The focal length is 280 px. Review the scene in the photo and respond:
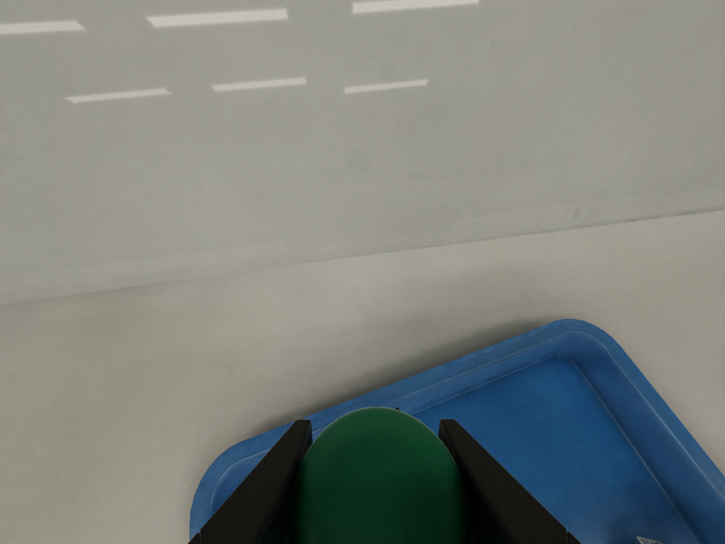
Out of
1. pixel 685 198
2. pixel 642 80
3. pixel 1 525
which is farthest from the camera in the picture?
pixel 685 198

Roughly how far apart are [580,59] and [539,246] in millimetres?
175

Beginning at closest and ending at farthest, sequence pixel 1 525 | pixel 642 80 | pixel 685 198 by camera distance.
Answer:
pixel 1 525 → pixel 642 80 → pixel 685 198

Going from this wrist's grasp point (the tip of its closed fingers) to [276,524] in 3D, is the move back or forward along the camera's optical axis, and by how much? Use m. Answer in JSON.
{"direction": "back", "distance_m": 0.028}

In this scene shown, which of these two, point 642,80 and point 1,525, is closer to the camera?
point 1,525

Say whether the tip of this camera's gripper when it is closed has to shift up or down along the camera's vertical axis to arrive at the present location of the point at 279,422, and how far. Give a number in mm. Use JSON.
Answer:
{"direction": "down", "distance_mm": 79}

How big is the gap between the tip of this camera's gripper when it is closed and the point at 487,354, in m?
0.176

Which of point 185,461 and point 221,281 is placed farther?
point 221,281

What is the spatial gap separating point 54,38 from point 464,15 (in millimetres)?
286

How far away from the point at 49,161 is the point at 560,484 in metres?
0.475

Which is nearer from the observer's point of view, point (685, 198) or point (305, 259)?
point (305, 259)

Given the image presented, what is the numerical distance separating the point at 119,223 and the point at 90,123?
8.6 cm

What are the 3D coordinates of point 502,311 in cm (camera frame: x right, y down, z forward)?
(14.3, 4.1, 28.3)

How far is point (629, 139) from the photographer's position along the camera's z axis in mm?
284

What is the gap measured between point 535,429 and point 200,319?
32.2 cm

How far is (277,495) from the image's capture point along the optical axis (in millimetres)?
55

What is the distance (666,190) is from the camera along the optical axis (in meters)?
0.327

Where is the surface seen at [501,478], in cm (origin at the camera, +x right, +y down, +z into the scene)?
(2.9, 4.4, 5.8)

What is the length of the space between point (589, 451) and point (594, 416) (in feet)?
0.093

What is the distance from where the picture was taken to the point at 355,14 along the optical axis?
0.661 feet

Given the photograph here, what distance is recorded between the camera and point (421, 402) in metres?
0.230

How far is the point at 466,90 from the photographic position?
0.783 ft

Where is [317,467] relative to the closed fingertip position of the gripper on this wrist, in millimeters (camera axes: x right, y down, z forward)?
(-12, -5, -22)

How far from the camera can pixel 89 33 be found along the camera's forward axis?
0.619 ft

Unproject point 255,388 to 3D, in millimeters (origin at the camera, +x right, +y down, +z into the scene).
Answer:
(-96, 105, 249)

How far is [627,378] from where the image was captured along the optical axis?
0.219m

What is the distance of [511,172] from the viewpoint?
0.943 feet
